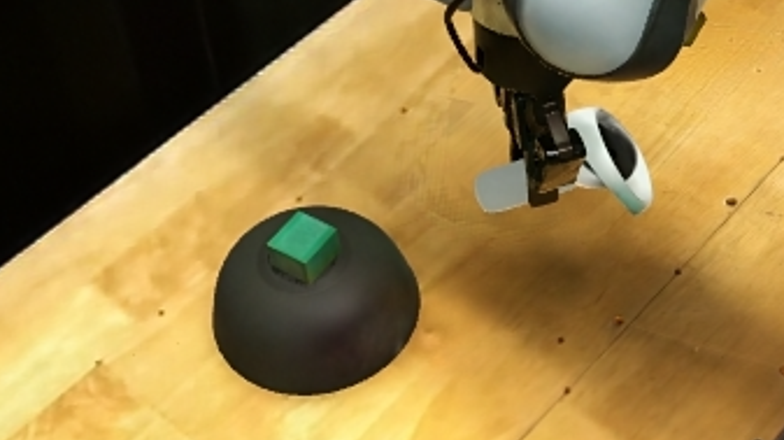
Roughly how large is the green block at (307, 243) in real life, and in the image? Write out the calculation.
True size ≈ 4.7 cm
Edge pixels: (284, 269), (326, 223)
Size in pixels = √((326 - 284)² + (269 - 223)²) = 62 px
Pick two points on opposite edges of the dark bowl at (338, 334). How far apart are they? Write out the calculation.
True size ≈ 15.8 cm
Edge pixels: (239, 375), (383, 231)
Size in pixels = √((383 - 239)² + (375 - 231)²) = 204 px
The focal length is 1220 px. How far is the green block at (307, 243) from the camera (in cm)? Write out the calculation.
Distance = focal length × true size / size in pixels = 1220 × 4.7 / 62 = 92.5 cm
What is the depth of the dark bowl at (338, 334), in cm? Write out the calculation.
Distance = focal length × true size / size in pixels = 1220 × 15.8 / 204 = 94.5 cm
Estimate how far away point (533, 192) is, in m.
0.87
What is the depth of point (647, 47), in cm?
57.9
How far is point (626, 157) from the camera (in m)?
0.90
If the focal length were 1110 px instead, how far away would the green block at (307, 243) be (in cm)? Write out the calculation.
Distance = focal length × true size / size in pixels = 1110 × 4.7 / 62 = 84.1 cm
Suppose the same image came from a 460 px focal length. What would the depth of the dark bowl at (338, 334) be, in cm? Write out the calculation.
Distance = focal length × true size / size in pixels = 460 × 15.8 / 204 = 35.6 cm
